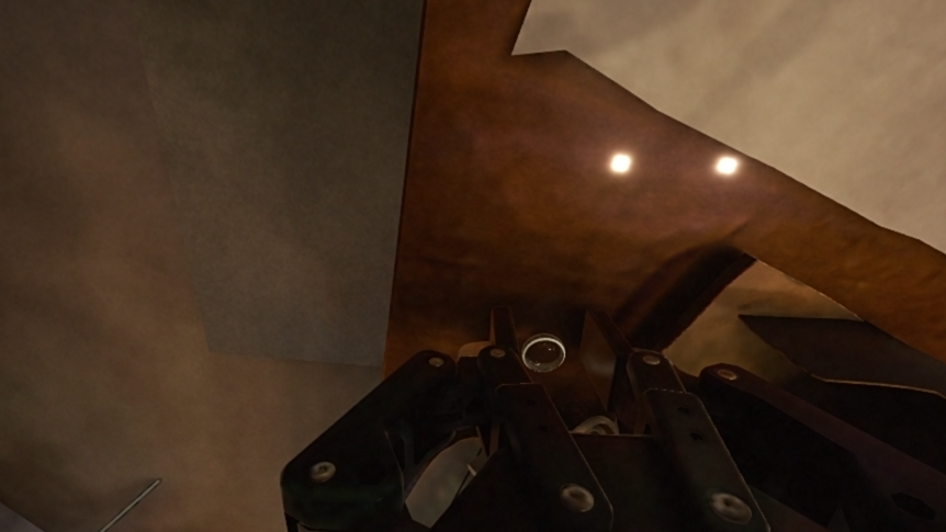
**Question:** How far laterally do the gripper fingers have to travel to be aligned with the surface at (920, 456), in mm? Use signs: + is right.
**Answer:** 181

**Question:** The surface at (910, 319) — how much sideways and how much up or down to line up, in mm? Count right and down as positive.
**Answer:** [143, -6]

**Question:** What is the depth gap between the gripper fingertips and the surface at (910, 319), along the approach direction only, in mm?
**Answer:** 5

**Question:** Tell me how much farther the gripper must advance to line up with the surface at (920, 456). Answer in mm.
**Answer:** 11

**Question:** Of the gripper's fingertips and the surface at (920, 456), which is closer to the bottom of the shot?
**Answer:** the surface at (920, 456)

